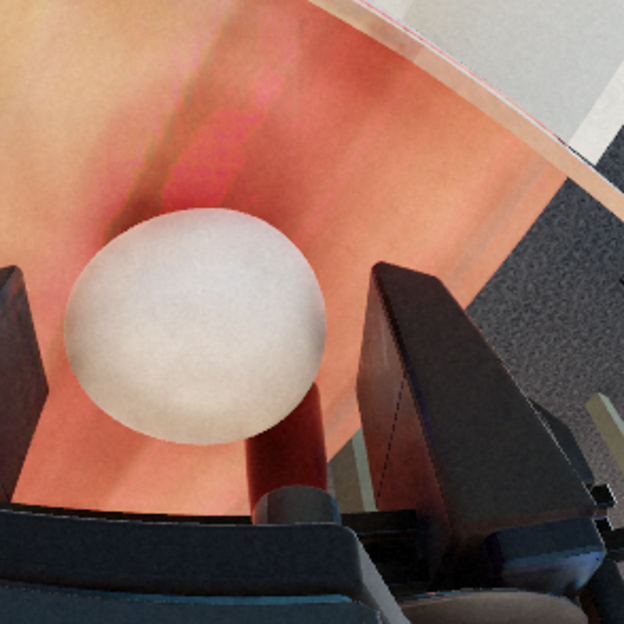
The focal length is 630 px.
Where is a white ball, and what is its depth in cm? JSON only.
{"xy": [247, 353], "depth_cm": 8.4}
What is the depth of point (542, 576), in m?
0.04
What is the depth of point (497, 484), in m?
0.05
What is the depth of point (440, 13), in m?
0.19
